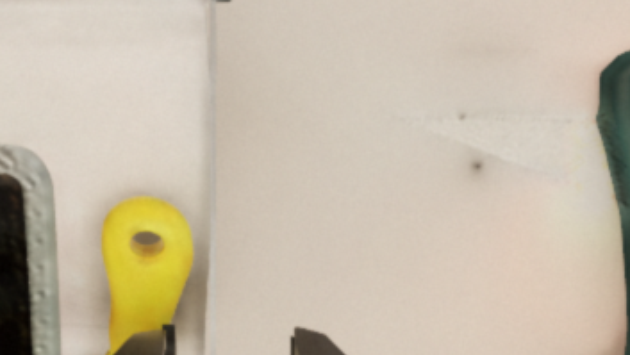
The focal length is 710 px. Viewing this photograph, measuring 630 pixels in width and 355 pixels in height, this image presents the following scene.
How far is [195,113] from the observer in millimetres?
210

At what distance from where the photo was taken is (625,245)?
0.811 meters

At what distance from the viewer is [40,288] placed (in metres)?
0.207

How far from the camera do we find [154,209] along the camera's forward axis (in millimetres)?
200

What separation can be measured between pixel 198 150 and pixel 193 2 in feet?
0.138

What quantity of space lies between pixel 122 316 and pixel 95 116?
2.35 inches

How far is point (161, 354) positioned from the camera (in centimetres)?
15.7

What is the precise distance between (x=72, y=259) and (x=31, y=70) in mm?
58

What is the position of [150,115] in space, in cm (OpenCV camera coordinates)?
(-4.8, -1.8, 20.8)

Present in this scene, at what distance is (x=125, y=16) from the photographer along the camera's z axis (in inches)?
7.99

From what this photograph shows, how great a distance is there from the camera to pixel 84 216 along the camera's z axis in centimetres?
21.0

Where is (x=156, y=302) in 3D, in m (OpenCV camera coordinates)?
(-0.047, 0.037, 0.205)

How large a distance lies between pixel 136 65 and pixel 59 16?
0.083 feet

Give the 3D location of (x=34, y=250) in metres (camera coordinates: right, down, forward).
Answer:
(-0.084, 0.022, 0.205)

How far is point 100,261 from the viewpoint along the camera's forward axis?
21.3cm

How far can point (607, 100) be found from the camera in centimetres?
77.9
